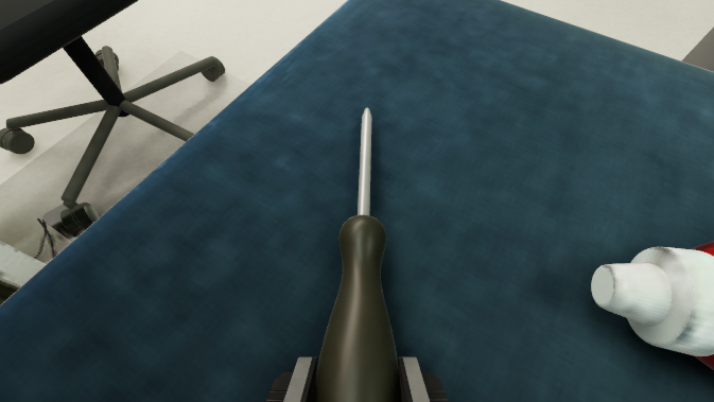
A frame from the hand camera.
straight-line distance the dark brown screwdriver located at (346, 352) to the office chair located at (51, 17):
85 cm
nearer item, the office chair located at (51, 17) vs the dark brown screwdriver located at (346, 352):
The dark brown screwdriver
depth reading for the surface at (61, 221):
93 cm
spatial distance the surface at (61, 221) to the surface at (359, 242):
109 cm
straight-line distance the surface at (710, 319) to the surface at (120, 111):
124 cm
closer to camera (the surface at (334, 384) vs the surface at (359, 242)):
The surface at (334, 384)
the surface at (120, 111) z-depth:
103 cm
